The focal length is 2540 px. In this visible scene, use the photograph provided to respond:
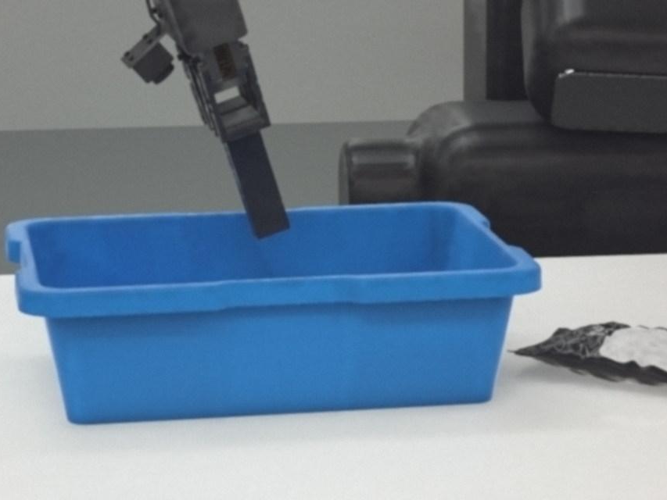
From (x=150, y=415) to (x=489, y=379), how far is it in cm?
20.8

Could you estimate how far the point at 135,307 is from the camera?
1479 millimetres

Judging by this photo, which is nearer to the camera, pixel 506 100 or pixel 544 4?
pixel 544 4

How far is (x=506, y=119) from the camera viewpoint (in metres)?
2.116

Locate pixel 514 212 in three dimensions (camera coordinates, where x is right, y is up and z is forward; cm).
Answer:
(14.8, 3.0, 208.0)

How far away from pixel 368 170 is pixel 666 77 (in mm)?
261

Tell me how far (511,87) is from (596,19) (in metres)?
0.199

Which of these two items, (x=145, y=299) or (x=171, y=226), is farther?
(x=171, y=226)

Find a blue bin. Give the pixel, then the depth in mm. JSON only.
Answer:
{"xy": [224, 290], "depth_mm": 1491}

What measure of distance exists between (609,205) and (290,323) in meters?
0.632

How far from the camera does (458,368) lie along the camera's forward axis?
1542 millimetres

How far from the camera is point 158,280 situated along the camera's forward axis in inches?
66.67

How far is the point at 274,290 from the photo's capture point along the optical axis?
149.8 cm

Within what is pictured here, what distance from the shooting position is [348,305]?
1.516 metres

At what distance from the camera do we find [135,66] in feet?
5.198

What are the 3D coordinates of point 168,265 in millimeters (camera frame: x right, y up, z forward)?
(-110, -10, 1694)

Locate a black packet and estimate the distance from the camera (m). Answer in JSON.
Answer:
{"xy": [632, 348], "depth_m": 1.586}

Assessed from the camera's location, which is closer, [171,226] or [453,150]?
[171,226]

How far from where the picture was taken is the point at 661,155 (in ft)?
6.850
